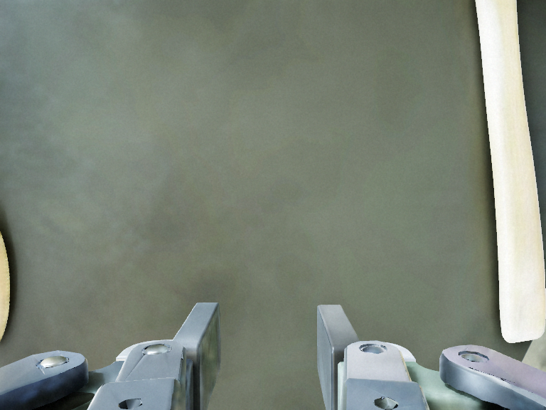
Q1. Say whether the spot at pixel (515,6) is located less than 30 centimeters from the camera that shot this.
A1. yes

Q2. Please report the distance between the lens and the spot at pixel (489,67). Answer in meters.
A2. Roughly 0.205 meters from the viewpoint.

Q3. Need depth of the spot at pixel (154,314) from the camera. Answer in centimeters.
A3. I'd estimate 18.7 centimeters.

